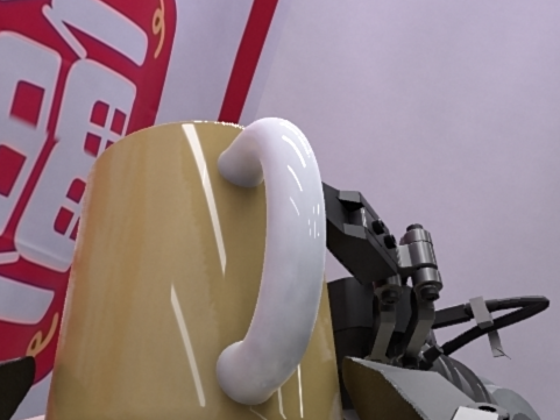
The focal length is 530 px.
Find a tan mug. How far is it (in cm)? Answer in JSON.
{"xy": [160, 399], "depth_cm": 11.8}
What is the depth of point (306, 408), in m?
0.13
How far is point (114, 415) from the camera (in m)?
0.12
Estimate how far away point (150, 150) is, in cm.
16.3
